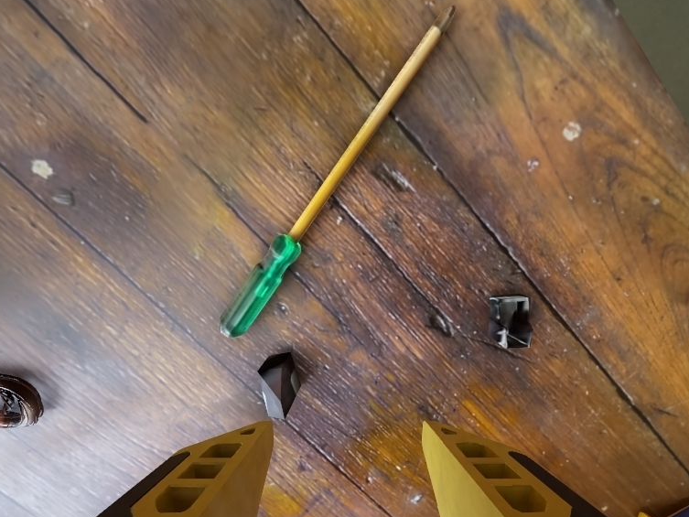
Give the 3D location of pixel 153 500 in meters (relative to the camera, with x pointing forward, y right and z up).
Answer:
(0.067, -0.050, -0.063)

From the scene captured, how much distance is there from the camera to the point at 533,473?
7.9 cm

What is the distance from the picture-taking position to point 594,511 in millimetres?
64

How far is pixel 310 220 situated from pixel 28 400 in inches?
8.67

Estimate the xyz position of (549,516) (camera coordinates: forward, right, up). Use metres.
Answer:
(0.063, 0.050, -0.062)

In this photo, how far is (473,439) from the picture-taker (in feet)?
0.324

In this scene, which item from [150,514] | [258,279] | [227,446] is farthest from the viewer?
[258,279]

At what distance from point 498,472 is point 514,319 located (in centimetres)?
11.3

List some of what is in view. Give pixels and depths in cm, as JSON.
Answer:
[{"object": "small copper coil", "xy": [10, 383], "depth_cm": 16.7}, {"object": "dark faceted block", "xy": [275, 386], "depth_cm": 15.5}, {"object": "green handled screwdriver", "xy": [241, 309], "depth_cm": 15.3}]

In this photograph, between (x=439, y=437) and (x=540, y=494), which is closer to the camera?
(x=540, y=494)

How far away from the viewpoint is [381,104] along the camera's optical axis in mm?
140

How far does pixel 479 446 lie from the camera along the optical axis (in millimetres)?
96

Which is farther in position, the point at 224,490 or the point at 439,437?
the point at 439,437

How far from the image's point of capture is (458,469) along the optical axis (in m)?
0.084

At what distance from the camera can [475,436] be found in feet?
0.333

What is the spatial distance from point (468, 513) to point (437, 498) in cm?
2.9

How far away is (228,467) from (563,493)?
0.318 ft

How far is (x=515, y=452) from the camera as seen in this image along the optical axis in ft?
0.296
